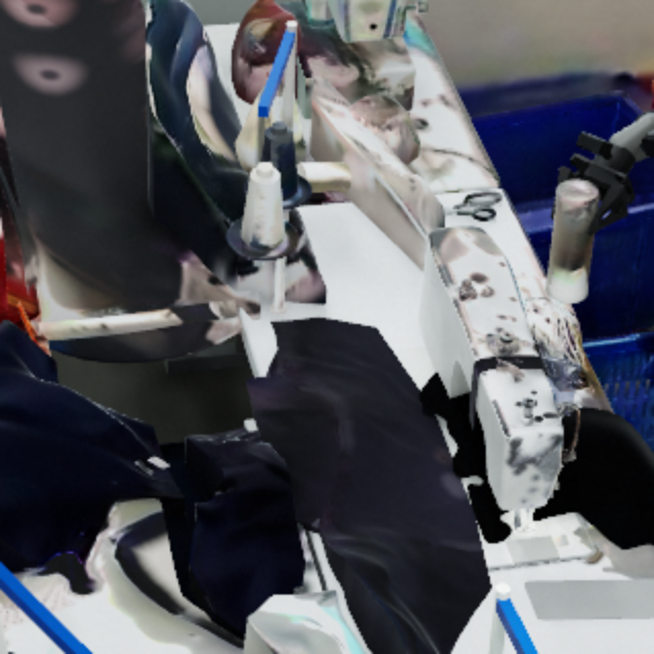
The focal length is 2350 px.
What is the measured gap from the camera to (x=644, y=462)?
3.512m

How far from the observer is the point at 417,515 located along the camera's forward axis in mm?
3415

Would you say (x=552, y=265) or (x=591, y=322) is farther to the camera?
(x=591, y=322)

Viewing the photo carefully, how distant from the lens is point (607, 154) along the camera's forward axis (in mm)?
3544

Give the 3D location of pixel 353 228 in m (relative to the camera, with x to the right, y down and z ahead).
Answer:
(0.045, -0.168, 4.000)

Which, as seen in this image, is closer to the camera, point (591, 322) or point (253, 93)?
point (253, 93)

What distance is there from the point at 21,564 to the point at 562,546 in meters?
0.775

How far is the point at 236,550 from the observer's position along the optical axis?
3.324m

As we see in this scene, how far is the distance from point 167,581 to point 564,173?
2.893 feet

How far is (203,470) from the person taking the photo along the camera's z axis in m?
3.497

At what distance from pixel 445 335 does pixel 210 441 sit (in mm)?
396

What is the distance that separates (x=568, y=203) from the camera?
3.541 meters

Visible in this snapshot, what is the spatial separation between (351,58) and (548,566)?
1.252 m

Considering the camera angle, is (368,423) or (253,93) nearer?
(368,423)

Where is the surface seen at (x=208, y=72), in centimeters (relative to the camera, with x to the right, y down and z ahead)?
(-20.6, -44.0, 406.8)

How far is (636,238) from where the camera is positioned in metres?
4.873

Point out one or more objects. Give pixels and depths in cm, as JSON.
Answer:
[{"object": "white sewing machine", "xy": [466, 263], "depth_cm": 358.0}, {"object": "dark fabric", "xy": [249, 509], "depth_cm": 337.2}, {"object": "upright cylinder", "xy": [577, 265], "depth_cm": 360.4}]

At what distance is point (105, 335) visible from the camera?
3770 mm
